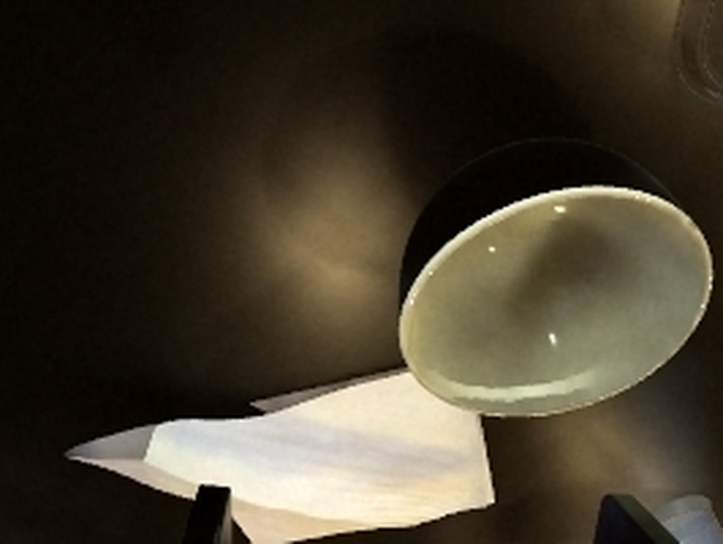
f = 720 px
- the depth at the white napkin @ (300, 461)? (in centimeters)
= 37.5
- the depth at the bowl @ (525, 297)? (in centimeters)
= 29.1
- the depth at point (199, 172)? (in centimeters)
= 25.8
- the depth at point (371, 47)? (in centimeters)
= 23.0
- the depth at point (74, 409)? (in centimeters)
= 35.2
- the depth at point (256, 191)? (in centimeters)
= 26.7
